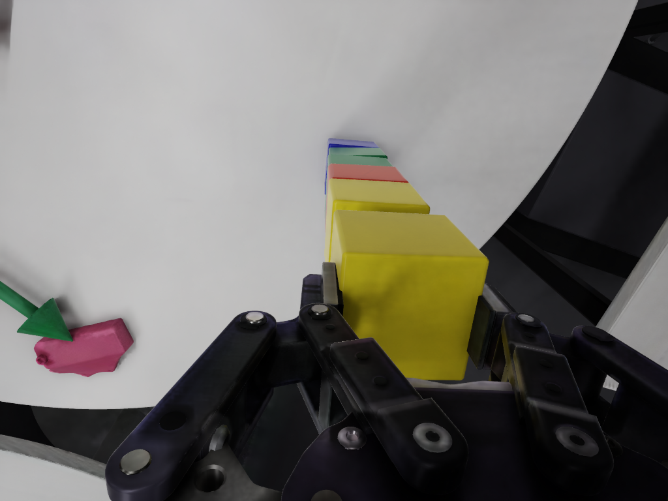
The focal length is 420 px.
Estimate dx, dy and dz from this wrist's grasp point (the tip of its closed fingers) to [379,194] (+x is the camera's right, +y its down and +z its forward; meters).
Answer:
(0.000, -0.044, 0.052)

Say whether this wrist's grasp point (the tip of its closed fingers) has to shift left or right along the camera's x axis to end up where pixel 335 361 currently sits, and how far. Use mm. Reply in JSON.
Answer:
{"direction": "left", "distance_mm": 24}

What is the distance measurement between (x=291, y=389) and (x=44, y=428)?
2.871 ft

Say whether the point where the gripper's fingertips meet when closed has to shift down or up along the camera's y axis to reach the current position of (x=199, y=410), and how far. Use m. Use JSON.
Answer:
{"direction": "down", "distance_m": 0.018}

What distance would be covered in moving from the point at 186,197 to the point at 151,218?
0.047 meters

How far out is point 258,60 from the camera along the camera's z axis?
0.414m

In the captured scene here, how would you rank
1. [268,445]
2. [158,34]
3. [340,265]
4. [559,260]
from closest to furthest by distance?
[340,265], [158,34], [559,260], [268,445]

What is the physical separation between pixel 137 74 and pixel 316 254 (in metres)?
0.258

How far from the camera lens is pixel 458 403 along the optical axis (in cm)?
9.4

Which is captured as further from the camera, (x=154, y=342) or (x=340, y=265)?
(x=154, y=342)

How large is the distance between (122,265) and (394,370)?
47.1 centimetres

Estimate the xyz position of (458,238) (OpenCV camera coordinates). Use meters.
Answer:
(0.046, -0.004, 0.156)

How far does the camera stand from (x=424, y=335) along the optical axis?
0.149m

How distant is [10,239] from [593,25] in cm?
64.9

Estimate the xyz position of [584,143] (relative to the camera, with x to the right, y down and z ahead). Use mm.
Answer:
(578, -248, 979)

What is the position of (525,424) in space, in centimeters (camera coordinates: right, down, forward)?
(4.0, 3.6, 8.9)

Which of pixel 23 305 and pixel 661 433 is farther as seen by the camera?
pixel 23 305

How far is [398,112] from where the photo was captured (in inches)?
17.14

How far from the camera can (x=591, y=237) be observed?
1.064m

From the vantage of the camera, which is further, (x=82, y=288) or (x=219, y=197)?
(x=82, y=288)

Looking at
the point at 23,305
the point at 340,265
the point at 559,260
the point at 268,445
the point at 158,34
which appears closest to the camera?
the point at 340,265

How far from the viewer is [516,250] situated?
97.9 centimetres

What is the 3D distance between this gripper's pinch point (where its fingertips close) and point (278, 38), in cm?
32.8

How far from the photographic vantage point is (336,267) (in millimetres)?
155

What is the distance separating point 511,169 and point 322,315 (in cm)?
40.6

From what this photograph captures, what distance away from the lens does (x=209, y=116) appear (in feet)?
1.415

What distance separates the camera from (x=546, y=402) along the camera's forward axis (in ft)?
0.284
